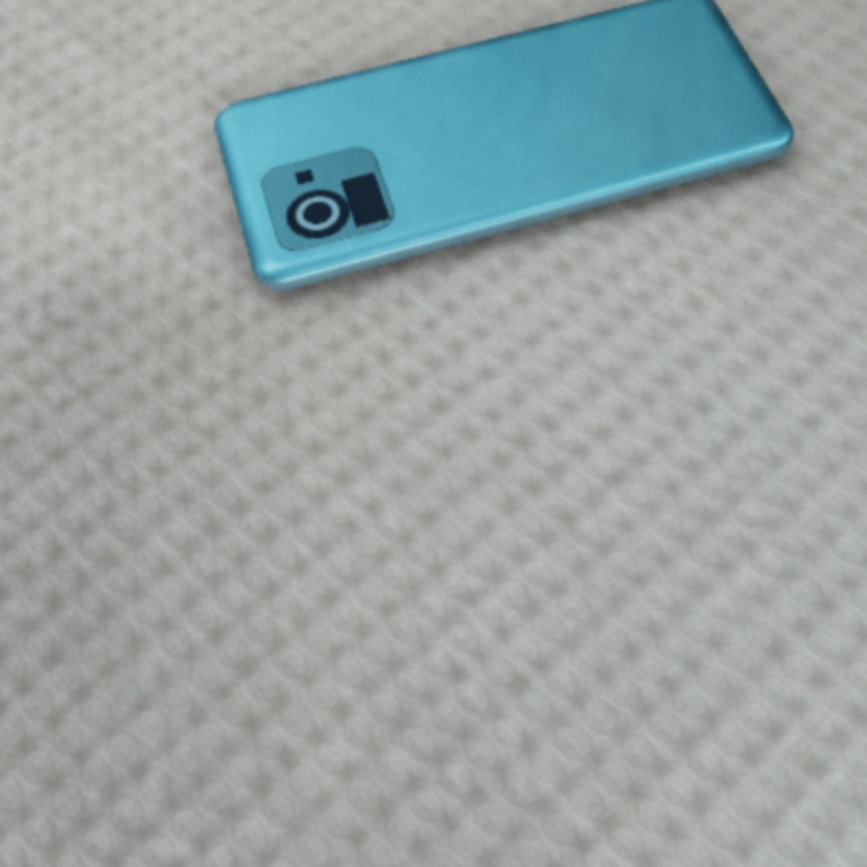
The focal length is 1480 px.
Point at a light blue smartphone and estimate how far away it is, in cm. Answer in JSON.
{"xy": [479, 158], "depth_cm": 43.2}
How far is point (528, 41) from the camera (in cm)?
46.3
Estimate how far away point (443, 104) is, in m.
0.446
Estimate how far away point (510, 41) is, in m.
0.463
